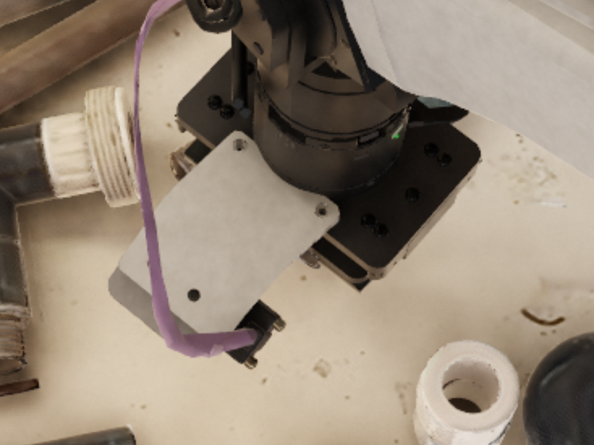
the black elbow pipe near [89, 138] distance from viewpoint - 87 cm.
the white ring adapter near [439, 416] depth value - 82 cm.
straight-line distance the white ring adapter near [439, 416] to point [297, 29] - 23 cm.
point [140, 398] distance to camera - 87 cm.
estimated depth of point [114, 251] - 90 cm.
shallower of point [263, 262] and point [303, 23] - Point [303, 23].
